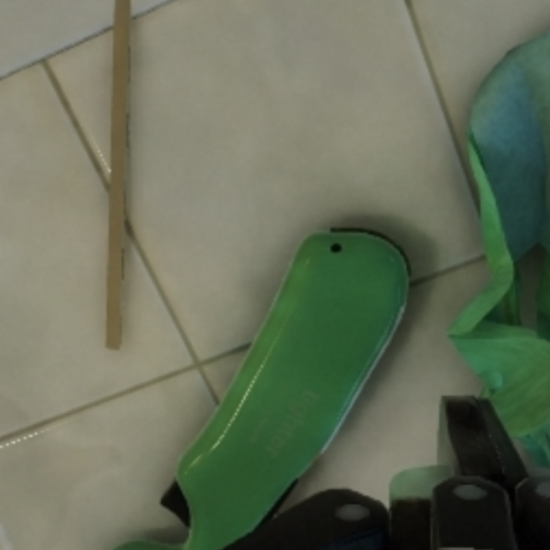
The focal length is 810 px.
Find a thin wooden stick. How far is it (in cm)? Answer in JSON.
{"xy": [125, 38], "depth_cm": 25.4}
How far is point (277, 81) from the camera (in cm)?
26.0
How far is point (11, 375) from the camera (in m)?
0.299
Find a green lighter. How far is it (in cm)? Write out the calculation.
Pixel: (342, 277)
Opposite edges: (217, 408), (308, 465)
Size in pixels = √((308 - 217)² + (465 - 408)²) = 107 px
Physical size ≈ 3.7 cm
Distance from the camera = focal length · physical size / size in pixels = 810 · 3.7 / 107 = 28.0 cm
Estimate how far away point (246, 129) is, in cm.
26.5
